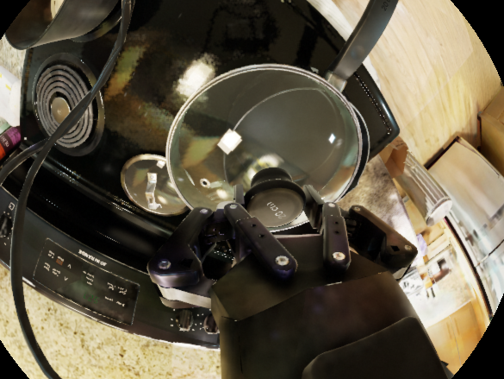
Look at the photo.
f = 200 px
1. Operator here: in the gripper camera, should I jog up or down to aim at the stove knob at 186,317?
down
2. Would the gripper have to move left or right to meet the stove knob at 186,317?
left
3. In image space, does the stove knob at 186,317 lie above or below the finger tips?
below
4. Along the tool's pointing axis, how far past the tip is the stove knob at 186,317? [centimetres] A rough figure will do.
6 cm
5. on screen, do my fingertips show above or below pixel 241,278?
above
